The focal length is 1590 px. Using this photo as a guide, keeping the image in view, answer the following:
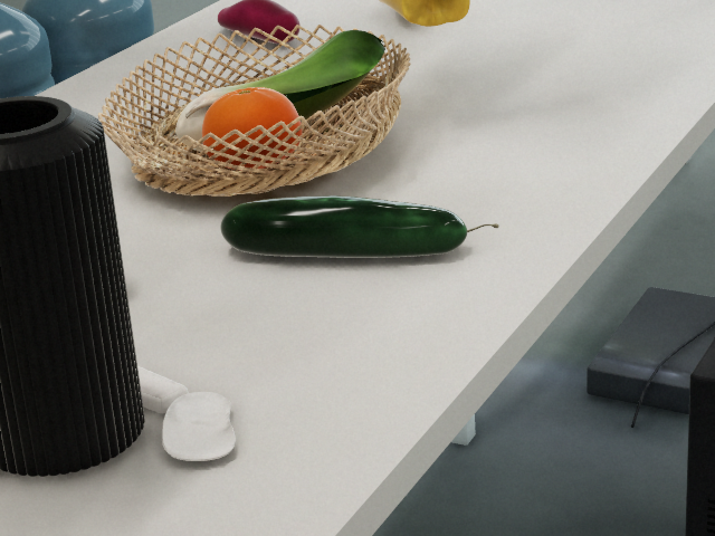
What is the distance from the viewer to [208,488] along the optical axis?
2.805 ft

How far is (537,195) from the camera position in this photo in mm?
1188

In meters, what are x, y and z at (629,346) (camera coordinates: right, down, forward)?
(0.415, 0.120, 2.424)

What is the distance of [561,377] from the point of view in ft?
8.025

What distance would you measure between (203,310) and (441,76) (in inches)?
19.17

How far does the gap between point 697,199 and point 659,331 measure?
2.094 feet

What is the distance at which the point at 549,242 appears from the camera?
111.2 centimetres

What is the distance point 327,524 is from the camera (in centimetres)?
81.7

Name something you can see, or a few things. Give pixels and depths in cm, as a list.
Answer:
- white long-handled utensil (182,436): 89.9 cm
- dark green cucumber (343,230): 108.6 cm
- tan wicker basket (180,173): 119.2 cm

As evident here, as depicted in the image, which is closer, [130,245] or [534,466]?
[130,245]

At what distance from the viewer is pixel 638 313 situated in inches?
99.29

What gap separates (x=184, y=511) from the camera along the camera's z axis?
836mm

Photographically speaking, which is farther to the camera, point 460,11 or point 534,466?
point 534,466

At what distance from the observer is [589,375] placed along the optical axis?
237.4 centimetres

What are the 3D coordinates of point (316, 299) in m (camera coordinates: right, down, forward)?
(-0.027, 0.021, 1.054)

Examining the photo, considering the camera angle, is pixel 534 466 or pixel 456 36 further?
pixel 534 466

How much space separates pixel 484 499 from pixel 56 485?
1349 mm

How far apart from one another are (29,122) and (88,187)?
8.0 cm
